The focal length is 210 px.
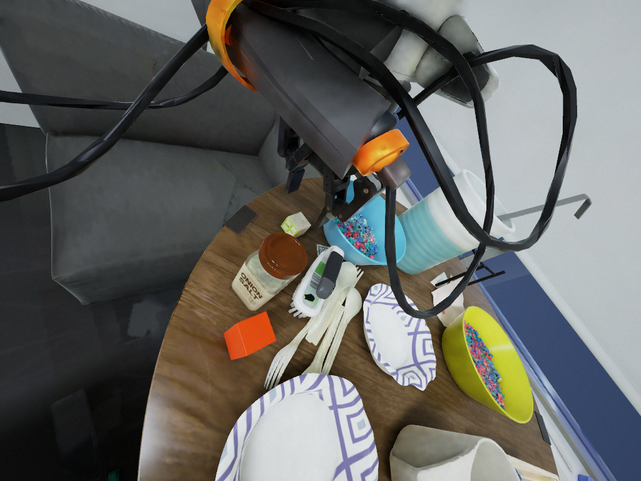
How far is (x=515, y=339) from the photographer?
3.150 ft

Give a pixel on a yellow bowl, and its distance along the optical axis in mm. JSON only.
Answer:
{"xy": [502, 363], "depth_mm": 413}

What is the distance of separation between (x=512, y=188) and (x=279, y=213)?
883 mm

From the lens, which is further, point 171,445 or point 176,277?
point 176,277

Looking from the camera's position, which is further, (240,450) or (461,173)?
(461,173)

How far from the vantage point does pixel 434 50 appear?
122 mm

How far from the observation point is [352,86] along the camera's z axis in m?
0.096

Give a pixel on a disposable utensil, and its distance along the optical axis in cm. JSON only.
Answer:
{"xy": [325, 343], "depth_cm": 28.0}

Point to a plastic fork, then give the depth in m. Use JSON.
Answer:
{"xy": [288, 354], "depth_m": 0.236}

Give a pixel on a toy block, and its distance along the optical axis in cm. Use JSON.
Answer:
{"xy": [295, 220], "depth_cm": 32.5}

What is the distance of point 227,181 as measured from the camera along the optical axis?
113.2cm

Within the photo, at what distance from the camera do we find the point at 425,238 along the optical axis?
1.276 feet

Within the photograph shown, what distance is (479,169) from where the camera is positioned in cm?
82.8

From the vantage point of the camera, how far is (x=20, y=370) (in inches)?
29.12

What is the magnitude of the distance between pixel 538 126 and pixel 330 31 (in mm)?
976

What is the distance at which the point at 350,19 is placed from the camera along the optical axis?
0.371 feet

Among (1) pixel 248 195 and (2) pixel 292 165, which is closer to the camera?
(2) pixel 292 165

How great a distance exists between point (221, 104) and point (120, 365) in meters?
1.243

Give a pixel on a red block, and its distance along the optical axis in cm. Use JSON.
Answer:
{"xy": [240, 346], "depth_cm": 18.7}

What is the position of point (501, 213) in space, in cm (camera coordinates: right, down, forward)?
(33.8, -5.1, 39.1)

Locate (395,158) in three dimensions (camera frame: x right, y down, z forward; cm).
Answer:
(3.5, -3.8, 9.6)

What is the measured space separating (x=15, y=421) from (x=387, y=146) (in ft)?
4.432

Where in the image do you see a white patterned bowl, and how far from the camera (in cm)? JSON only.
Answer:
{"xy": [389, 334], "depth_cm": 34.9}
